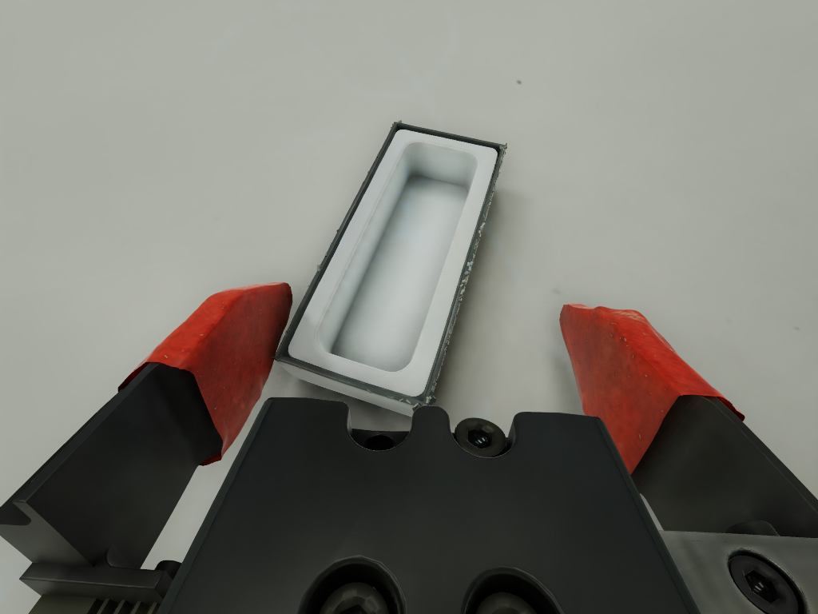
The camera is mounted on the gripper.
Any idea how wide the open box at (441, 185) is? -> 1.8 in
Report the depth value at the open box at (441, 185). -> 6.0 in
